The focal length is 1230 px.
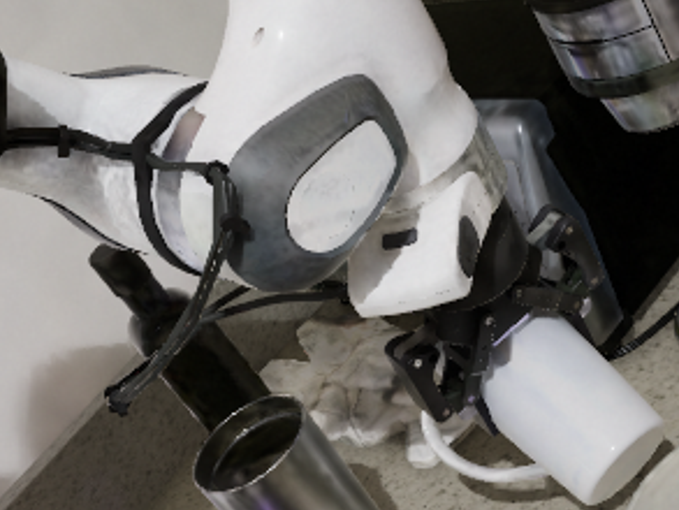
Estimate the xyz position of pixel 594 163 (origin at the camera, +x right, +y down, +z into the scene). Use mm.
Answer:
(185, -66, 883)

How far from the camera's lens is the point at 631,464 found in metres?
0.76

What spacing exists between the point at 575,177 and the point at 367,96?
33.0 cm

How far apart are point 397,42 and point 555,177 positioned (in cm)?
29.4

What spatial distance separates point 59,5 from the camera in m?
1.07

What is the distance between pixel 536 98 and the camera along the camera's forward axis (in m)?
0.86

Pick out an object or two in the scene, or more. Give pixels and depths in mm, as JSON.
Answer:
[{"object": "white mug", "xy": [541, 404], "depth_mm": 749}]

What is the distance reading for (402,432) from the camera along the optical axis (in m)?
1.00

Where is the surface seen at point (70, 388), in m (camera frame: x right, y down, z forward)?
(-0.232, 0.116, 1.092)

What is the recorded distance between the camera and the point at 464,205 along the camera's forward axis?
2.110 feet

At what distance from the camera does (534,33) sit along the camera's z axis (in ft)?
3.10

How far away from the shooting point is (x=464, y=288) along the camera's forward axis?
628 mm

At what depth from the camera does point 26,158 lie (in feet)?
2.00

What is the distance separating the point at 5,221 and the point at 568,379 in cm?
52.4

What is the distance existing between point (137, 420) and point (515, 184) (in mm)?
440
